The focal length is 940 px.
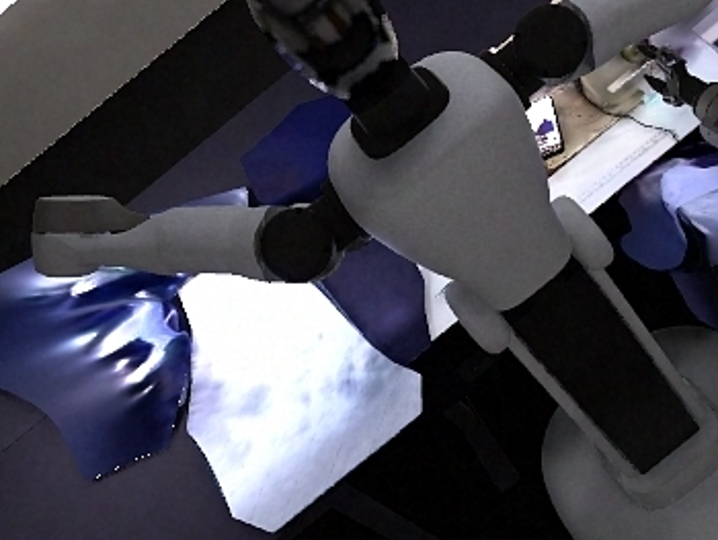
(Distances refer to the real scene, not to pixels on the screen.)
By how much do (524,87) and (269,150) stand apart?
1109 mm

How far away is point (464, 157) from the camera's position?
1165 millimetres

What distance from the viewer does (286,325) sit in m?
1.953

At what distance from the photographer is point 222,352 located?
2.017 m

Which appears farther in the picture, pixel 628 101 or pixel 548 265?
pixel 628 101

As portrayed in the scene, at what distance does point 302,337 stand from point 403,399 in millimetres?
278

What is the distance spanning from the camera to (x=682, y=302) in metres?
2.375

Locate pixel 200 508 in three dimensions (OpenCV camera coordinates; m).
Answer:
(-0.308, 0.466, 1.902)

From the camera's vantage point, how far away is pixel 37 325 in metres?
2.359

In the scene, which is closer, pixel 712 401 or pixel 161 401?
pixel 712 401

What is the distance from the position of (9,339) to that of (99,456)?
1.580ft

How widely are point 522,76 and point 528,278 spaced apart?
12.35 inches

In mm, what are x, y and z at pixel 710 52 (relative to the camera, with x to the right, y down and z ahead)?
(696, -432, 1787)

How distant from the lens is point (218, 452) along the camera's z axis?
1891mm

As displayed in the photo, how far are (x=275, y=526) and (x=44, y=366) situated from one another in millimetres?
820

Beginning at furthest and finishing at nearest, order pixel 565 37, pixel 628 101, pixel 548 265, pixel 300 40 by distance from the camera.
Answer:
pixel 628 101, pixel 548 265, pixel 565 37, pixel 300 40

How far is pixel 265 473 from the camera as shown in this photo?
1.814m

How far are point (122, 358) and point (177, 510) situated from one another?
1.297ft

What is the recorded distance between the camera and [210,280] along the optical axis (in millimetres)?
2127

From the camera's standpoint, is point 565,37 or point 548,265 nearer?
point 565,37

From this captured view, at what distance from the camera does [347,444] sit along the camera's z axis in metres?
1.761

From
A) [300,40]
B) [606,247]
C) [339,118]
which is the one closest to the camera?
[300,40]

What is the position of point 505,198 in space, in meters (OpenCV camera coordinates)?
(0.196, -0.096, 1.240)
